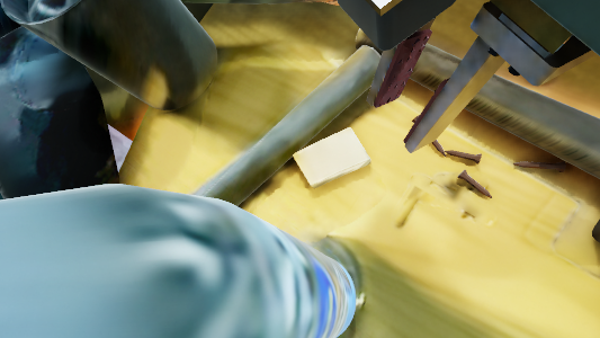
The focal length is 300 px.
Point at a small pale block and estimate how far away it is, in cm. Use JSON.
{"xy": [348, 157], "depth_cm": 23.7}
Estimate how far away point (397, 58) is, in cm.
12.7
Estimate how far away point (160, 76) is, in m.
0.255
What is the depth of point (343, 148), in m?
0.239
